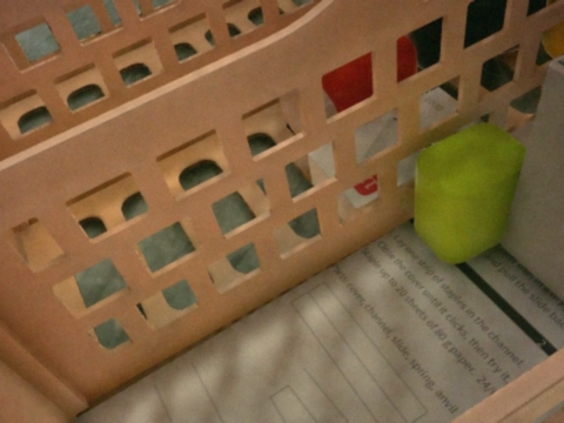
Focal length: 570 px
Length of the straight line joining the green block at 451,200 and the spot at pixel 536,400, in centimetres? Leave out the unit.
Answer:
8.9
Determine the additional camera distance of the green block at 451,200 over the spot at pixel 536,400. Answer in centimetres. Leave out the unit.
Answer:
8.5
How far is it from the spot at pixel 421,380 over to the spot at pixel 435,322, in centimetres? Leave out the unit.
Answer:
1.8
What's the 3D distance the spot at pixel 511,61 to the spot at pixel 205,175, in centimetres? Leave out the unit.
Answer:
13.0
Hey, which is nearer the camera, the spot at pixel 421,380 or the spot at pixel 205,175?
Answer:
spot at pixel 421,380
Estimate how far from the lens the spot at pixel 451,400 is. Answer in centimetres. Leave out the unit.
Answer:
14.7
